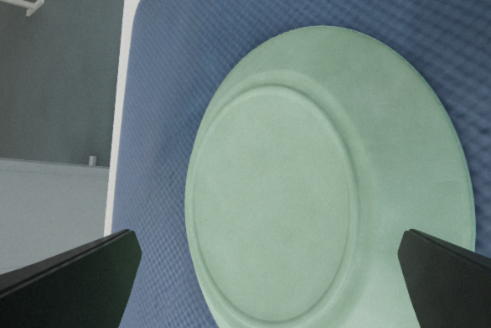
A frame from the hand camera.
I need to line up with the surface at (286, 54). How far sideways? right: 0.4 inches
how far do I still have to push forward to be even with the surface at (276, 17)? 6.6 inches
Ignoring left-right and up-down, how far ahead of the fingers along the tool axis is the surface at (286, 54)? 4.9 inches
